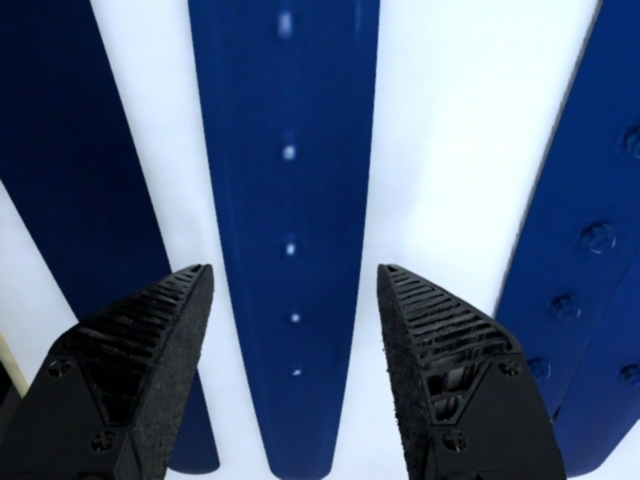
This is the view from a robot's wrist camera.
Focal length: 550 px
Input: Which one's nearer, the point at 237,439 or the point at 507,24?
Output: the point at 507,24
Input: What's the camera-distance offset of the point at 364,133 beyond the point at 533,473?
Output: 50 mm
Input: What's the camera depth reading for the blue strap at pixel 312,125?
Output: 146 mm
Input: Need depth of the point at 158,136 from the camera.
Output: 151 mm
